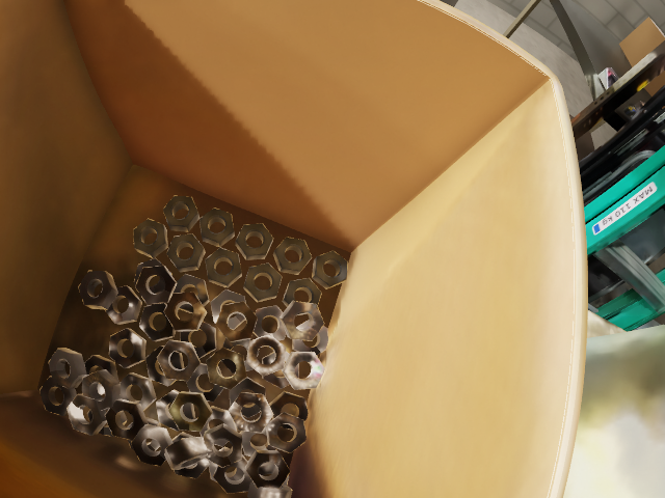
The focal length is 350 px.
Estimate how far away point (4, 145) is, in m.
0.054
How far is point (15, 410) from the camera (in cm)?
6.7
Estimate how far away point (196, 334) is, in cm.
11.8
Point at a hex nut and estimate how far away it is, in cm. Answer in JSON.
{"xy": [236, 337], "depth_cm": 10.9}
